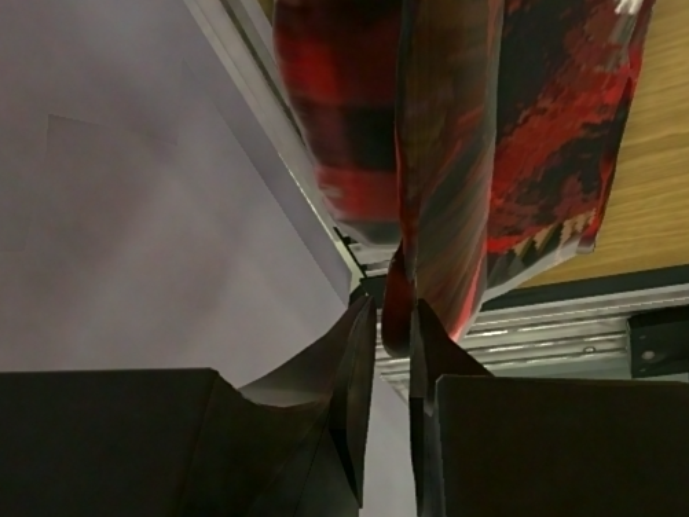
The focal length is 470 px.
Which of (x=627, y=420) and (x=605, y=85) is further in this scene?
(x=605, y=85)

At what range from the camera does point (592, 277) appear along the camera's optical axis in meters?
0.28

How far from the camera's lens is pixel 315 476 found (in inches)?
2.60

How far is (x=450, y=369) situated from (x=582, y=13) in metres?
0.13

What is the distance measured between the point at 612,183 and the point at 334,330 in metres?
0.18

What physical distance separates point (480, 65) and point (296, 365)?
0.09 meters

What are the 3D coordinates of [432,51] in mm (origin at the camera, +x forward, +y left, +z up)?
(94, -19, 44)

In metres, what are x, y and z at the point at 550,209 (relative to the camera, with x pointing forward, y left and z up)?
(0.215, -0.100, 0.024)

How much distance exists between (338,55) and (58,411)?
0.589ft

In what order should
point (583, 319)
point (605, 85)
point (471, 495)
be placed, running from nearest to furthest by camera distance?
point (471, 495), point (605, 85), point (583, 319)

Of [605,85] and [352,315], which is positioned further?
[605,85]

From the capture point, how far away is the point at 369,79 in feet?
0.63

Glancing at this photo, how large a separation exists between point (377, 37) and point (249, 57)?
0.234 ft

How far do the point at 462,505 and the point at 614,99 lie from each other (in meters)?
0.20

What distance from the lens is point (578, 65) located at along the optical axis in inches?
6.26

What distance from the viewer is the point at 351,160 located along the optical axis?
0.23 metres

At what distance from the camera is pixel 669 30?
16.3 cm

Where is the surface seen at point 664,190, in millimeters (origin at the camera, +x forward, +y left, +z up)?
(224, -167, 35)

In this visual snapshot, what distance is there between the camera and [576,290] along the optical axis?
0.30 m

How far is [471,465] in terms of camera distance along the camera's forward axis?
2.9 cm

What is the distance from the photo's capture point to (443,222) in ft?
0.48

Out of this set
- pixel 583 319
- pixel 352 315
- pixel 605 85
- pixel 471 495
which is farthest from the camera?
pixel 583 319

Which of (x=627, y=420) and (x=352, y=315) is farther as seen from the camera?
(x=352, y=315)
